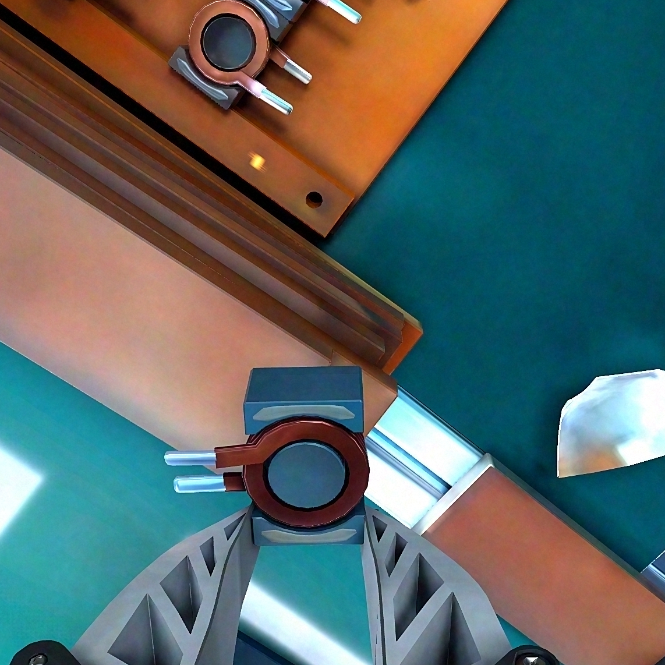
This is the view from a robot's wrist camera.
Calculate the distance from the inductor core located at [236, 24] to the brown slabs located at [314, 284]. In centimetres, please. about 8.2 centimetres
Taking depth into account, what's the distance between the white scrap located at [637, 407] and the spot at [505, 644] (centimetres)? about 17.8 centimetres
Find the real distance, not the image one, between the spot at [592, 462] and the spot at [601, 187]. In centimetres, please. about 9.6 centimetres
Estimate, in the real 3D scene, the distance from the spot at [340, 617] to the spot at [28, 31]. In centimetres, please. about 25.3 centimetres
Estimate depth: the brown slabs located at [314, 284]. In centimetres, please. about 25.0 centimetres
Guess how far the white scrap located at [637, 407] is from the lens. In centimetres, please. about 29.0 centimetres
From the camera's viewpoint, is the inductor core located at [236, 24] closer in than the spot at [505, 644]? no
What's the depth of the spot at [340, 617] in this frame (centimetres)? about 35.1 centimetres
